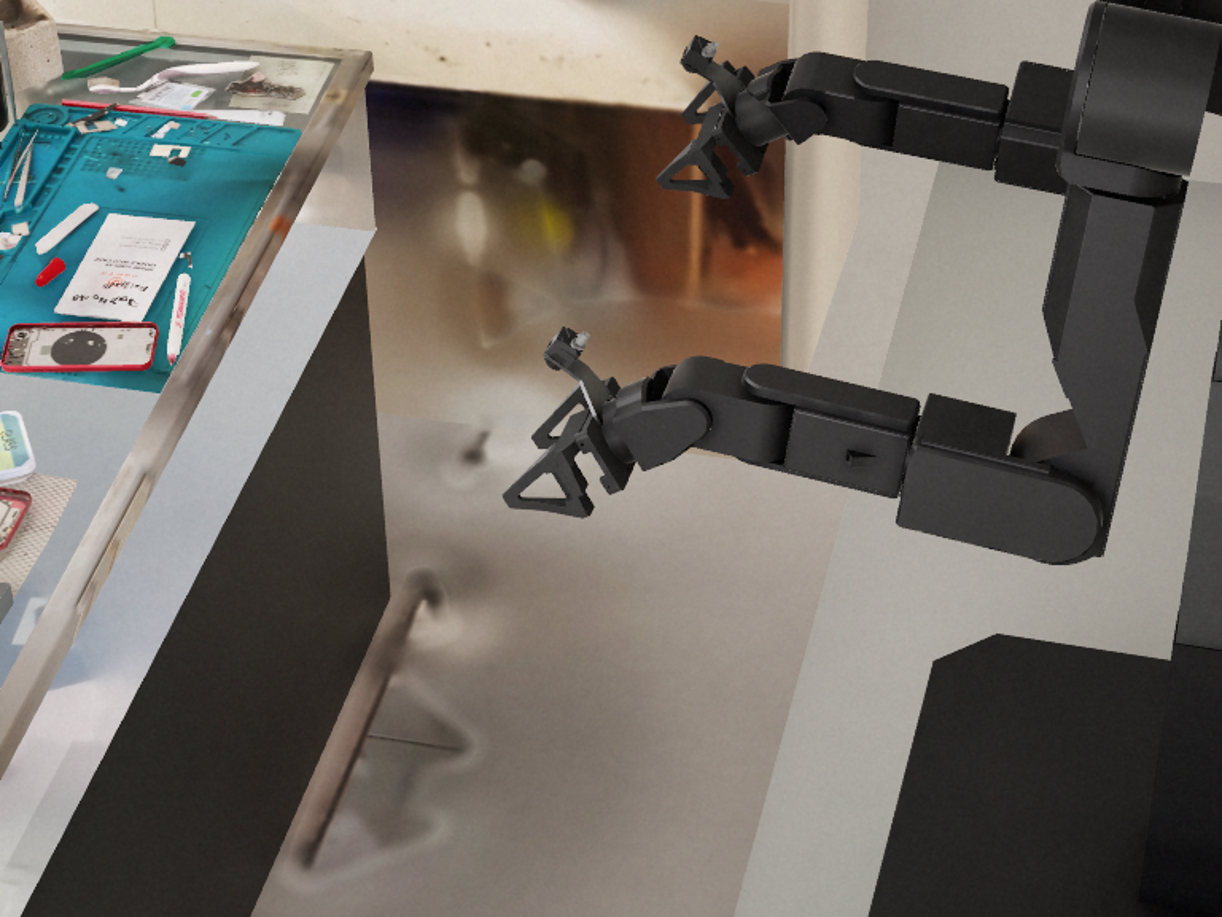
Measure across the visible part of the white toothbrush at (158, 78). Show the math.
Real span ≈ 18.7 cm
Edges: (89, 88), (258, 64)
Span in the image = √((258 - 89)² + (88 - 64)²) = 171 px
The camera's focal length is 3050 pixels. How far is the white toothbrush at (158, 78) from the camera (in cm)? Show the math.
Distance from the camera = focal length · real span / span in the image = 3050 · 18.7 / 171 = 333.5 cm
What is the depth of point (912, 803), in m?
3.21
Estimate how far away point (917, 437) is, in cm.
252.3
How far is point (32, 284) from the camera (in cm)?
301.7
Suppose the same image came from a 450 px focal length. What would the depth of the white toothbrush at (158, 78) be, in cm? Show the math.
Distance from the camera = focal length · real span / span in the image = 450 · 18.7 / 171 = 49.2 cm
